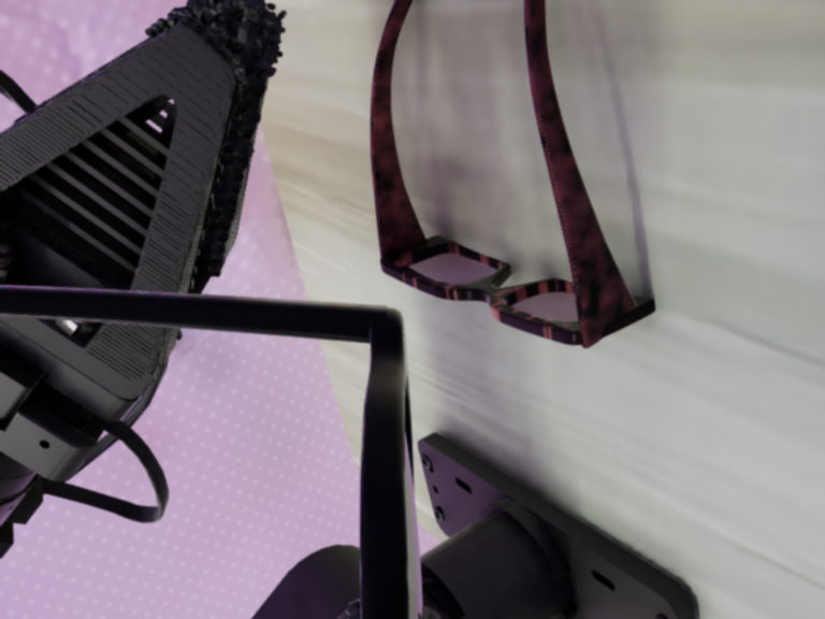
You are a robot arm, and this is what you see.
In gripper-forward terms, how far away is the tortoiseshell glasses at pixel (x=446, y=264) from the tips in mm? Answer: 327 mm
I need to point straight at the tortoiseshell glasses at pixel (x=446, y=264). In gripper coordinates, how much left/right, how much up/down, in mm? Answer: 20 mm to the right, 87 mm down
